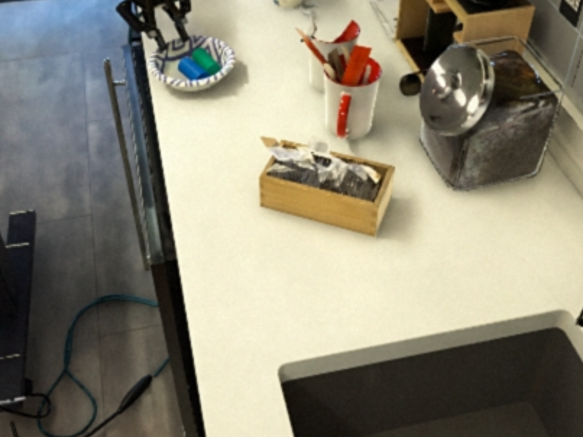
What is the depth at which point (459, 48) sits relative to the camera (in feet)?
3.509

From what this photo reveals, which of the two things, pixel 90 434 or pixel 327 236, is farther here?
pixel 90 434

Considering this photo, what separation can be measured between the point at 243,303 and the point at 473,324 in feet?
0.975

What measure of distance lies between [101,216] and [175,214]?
1.273 m

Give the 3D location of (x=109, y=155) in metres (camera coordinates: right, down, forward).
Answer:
(-0.610, -0.211, 2.507)

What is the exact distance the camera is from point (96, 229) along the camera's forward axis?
227.2 centimetres

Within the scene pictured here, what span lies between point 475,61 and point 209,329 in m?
0.513

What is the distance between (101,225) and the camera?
7.494 feet

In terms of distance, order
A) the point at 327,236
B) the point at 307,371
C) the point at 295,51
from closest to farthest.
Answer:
1. the point at 307,371
2. the point at 327,236
3. the point at 295,51

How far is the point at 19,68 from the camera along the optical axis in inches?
112.67

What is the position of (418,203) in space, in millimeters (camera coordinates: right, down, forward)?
(189, -23, 1121)

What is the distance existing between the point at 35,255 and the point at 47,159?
427mm

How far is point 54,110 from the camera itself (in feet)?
8.787

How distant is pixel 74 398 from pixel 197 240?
0.989 m

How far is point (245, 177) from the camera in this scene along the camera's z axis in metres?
1.162

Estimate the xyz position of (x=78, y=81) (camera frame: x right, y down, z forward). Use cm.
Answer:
(-79.9, -51.4, 280.1)

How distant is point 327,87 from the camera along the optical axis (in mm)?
1169

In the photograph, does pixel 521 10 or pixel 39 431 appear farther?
pixel 39 431

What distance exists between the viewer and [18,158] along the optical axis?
8.198 feet

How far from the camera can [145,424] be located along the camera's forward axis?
1824mm

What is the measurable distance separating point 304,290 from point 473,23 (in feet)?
1.569

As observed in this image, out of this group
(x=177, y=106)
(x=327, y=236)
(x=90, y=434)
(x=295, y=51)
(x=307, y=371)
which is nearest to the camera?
(x=307, y=371)
